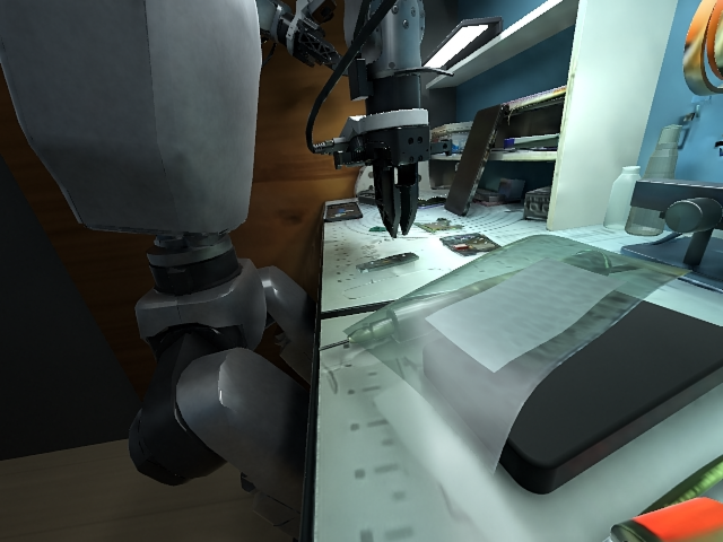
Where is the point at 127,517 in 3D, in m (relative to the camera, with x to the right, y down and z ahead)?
(-0.654, 0.689, 0.782)

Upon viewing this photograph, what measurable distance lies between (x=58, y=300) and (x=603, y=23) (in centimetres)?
126.4

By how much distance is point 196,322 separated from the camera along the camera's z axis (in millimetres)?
287

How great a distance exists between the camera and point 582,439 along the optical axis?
9.3 centimetres

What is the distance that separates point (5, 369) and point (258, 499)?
3.865ft

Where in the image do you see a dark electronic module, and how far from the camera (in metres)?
(394,262), 0.291 metres

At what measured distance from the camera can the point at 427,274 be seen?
0.869 feet

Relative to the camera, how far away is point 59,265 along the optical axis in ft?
2.521

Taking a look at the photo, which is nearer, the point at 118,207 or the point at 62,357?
the point at 118,207

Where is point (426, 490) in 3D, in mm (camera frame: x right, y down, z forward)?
(23, 78, 100)

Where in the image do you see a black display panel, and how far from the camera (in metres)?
(472,150), 0.442 metres

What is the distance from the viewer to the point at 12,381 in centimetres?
88.4

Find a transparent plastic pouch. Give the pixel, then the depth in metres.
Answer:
(453,344), 0.123 metres

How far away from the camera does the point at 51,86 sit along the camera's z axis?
0.180 meters

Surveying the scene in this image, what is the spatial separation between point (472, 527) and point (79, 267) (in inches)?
41.90

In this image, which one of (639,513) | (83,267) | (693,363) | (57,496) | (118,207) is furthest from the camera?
(57,496)

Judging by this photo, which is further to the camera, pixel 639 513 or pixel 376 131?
pixel 376 131

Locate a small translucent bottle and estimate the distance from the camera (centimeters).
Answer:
[625,190], 29.9 centimeters

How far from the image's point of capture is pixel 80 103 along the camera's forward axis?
185 millimetres

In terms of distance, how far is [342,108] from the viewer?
0.698 metres

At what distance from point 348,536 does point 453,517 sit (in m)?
0.035
